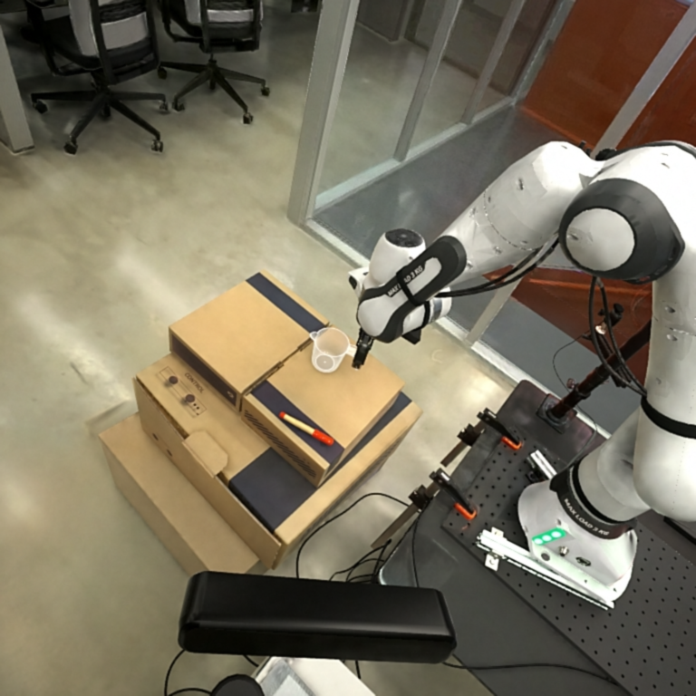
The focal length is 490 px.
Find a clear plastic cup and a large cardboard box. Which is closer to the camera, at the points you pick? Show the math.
Clear plastic cup: at (327, 339), depth ≈ 117.9 cm
Large cardboard box: at (248, 496), depth ≈ 107.0 cm
Depths: 107.0 < 117.9
Closer to the camera: large cardboard box
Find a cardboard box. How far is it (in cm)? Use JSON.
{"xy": [140, 471], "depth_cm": 130.0}
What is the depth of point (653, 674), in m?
0.82
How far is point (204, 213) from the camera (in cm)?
248.5
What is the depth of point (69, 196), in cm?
233.5
